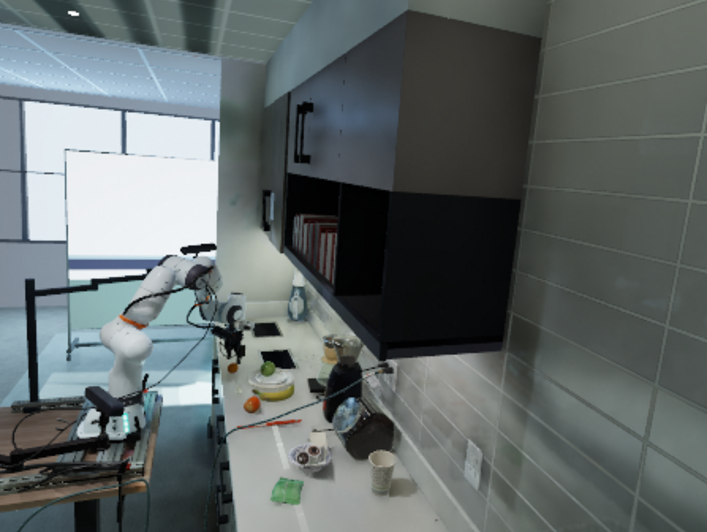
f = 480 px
Question: Report the depth value at the wall cupboard door near [282, 130].
[A] 7.6 feet
[B] 12.4 feet
Answer: [A] 7.6 feet

Question: what is distance of the surface at [255, 143] to the camera
[A] 9.9 feet
[B] 24.3 feet
[C] 15.6 feet
Answer: [A] 9.9 feet

Question: What depth would a depth sensor at the camera report for the patterned paper cup near [378, 472]?
[A] 5.1 feet
[B] 8.0 feet
Answer: [A] 5.1 feet

Question: Can you tell if the surface at [499, 238] is closer to the camera than the surface at [264, 352]?
[A] Yes
[B] No
Answer: [A] Yes

Question: Give me the direct distance from the wall cupboard door near [282, 130] to the patterned paper cup near [378, 472].
[A] 3.0 feet
[B] 9.0 feet
[C] 5.2 feet
Answer: [C] 5.2 feet

Question: From where this photo was taken, how far away is the surface at [416, 78]?
[A] 6.0 feet
[B] 1.7 feet
[C] 3.2 feet
Answer: [C] 3.2 feet

Question: depth from camera for the surface at [350, 374]
[A] 13.3 feet
[B] 1.5 feet
[C] 3.2 feet
[D] 6.5 feet
Answer: [D] 6.5 feet

Question: From the camera's point of view, is the surface at [554, 390] more than 1 foot away?
[A] No
[B] Yes
Answer: [B] Yes

